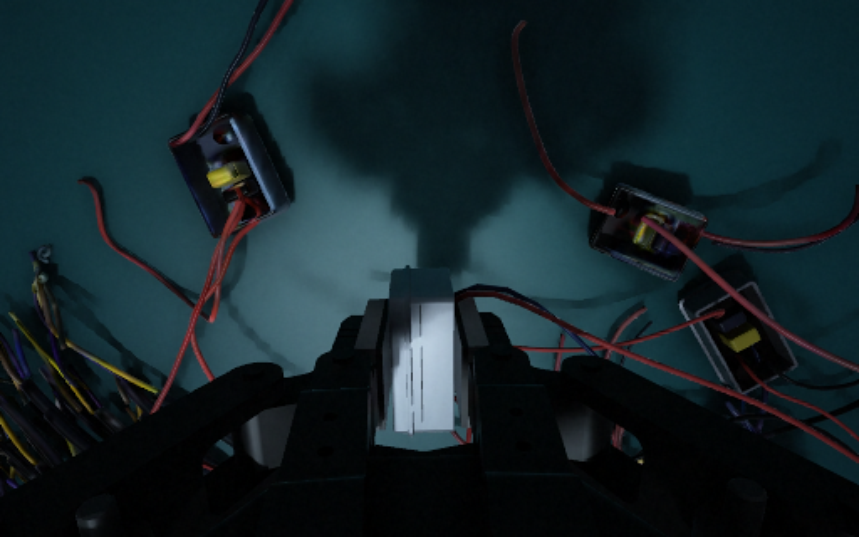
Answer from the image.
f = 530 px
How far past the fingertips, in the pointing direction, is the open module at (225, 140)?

roughly 59 mm

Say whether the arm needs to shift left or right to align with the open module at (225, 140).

left

